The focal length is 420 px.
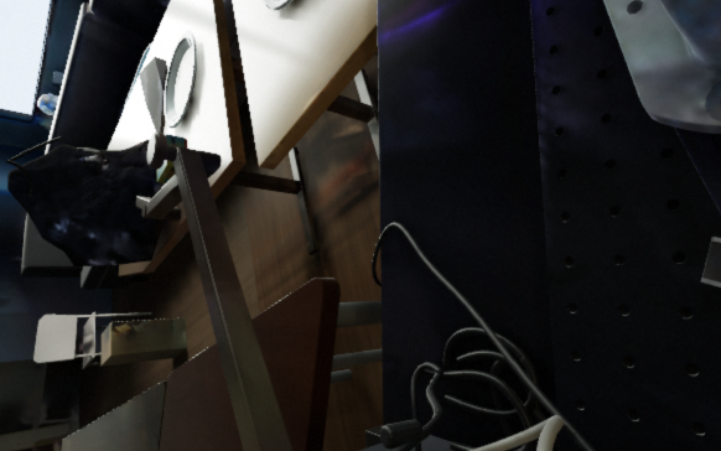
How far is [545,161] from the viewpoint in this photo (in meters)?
0.254

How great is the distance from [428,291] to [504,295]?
66 mm

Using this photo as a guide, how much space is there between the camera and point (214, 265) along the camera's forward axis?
0.344 m

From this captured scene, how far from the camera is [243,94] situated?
234.5 centimetres

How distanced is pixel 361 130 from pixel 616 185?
1.563 meters

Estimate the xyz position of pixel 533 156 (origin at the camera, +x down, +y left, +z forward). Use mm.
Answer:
(-44, -111, 274)

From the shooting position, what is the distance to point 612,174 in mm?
225

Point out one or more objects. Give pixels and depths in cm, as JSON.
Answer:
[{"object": "rucksack", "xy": [93, 208], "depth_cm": 107.7}, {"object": "plate", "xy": [187, 62], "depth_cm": 115.9}]

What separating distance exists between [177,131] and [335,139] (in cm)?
80.6

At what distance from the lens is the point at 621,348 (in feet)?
0.708

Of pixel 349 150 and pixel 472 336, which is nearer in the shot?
pixel 472 336

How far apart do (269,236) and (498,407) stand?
6.733 feet

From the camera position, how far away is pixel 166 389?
3.372 feet

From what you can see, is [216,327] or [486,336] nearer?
[486,336]

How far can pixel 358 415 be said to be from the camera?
5.262ft

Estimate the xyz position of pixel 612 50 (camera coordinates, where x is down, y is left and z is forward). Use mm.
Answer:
(-95, -137, 230)

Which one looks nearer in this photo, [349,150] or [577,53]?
[577,53]

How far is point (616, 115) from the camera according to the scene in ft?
0.741
